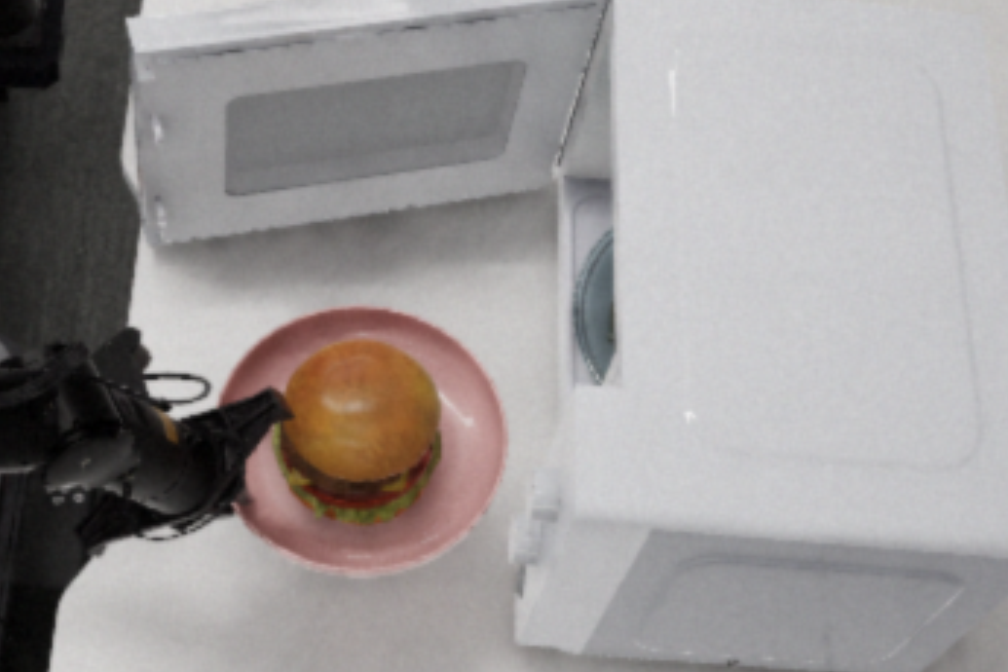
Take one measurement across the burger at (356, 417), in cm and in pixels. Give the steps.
Physical span ≈ 12.5 cm
Endpoints: (356, 338), (356, 522)
Span in pixels = 522 − 338 = 184 px
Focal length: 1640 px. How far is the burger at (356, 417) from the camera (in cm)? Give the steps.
Distance = focal length × physical span / span in pixels = 1640 × 12.5 / 184 = 111.4 cm
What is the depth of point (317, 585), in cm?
125.9
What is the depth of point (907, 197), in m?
1.14
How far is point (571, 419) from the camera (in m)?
1.06
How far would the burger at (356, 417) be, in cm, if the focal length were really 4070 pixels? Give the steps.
Distance = focal length × physical span / span in pixels = 4070 × 12.5 / 184 = 276.5 cm
